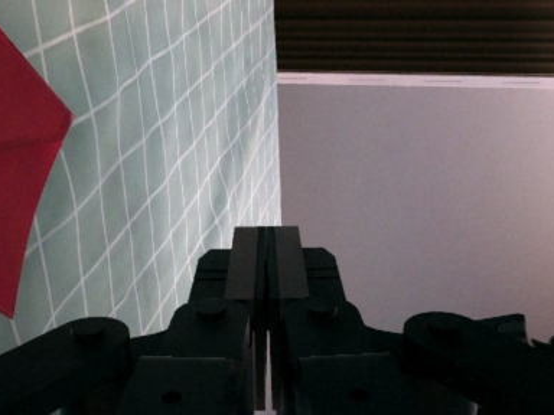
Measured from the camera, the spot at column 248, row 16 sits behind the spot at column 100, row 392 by 0.74 m.
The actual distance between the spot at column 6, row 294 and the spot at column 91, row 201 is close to 0.13 m.
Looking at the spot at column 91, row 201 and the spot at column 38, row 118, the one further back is the spot at column 91, row 201.
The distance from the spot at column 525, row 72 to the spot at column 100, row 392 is 1.63 m.
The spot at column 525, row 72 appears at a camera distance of 1.61 m.
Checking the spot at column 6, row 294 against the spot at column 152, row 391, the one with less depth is the spot at column 152, row 391.
